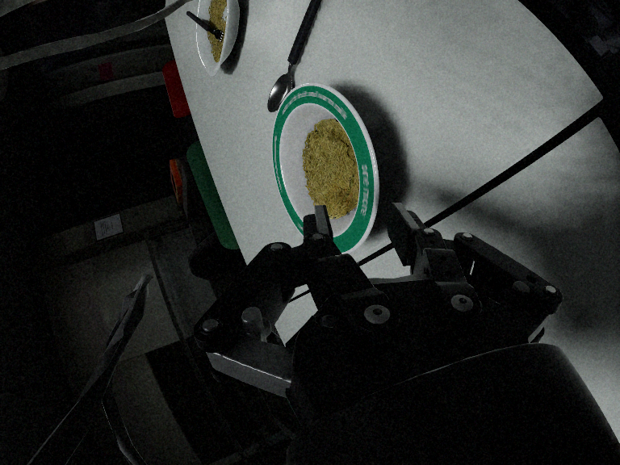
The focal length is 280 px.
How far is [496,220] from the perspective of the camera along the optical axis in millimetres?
168

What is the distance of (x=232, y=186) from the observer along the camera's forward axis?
0.648 m

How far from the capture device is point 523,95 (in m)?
0.124

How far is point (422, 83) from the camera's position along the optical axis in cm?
18.3

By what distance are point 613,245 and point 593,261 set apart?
17 mm

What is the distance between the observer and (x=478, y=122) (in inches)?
6.21

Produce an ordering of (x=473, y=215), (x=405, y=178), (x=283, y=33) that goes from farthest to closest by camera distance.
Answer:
(x=283, y=33)
(x=405, y=178)
(x=473, y=215)

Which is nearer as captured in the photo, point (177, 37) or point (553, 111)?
point (553, 111)

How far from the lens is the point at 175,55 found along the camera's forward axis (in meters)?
0.910

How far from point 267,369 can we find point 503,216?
177 mm

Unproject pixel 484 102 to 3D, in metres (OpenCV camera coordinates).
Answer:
(0.115, -0.086, 0.148)

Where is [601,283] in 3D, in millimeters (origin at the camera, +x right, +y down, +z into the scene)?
(180, 32, 105)

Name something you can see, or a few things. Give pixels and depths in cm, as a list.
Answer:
- spoon (283, 90): 34.0 cm
- white oval bowl (211, 63): 47.4 cm

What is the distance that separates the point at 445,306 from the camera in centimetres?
7.1

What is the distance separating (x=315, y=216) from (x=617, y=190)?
0.597 ft

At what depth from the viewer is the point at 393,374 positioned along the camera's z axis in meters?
0.061

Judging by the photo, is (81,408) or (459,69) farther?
(459,69)

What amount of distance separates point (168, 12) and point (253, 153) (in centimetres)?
42.9
